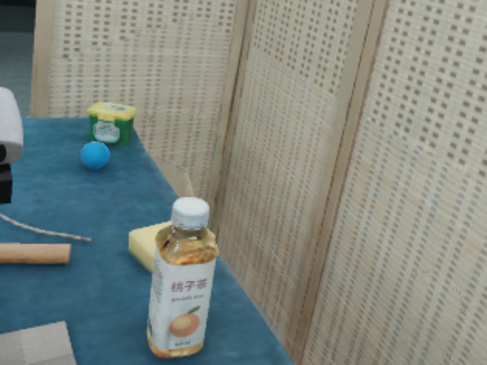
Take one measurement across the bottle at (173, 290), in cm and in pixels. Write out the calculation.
True size ≈ 6.8 cm
Edges: (150, 289), (210, 294)
Apparent size = √((210 - 150)² + (294 - 289)²) = 60 px
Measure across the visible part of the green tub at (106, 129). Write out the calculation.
True size ≈ 8.3 cm
Edges: (90, 129), (131, 132)
Apparent size = √((131 - 90)² + (132 - 129)²) = 41 px
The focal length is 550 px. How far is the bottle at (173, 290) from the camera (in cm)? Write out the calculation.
Depth = focal length · true size / apparent size = 550 · 6.8 / 60 = 62.3 cm
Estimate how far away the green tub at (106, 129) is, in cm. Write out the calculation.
Depth = focal length · true size / apparent size = 550 · 8.3 / 41 = 111.3 cm
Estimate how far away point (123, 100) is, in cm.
132.8
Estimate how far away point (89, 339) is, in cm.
63.2
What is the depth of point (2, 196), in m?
0.398
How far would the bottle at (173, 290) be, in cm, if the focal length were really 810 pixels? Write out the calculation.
Depth = focal length · true size / apparent size = 810 · 6.8 / 60 = 91.8 cm
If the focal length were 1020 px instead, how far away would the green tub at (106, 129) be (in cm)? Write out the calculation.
Depth = focal length · true size / apparent size = 1020 · 8.3 / 41 = 206.5 cm
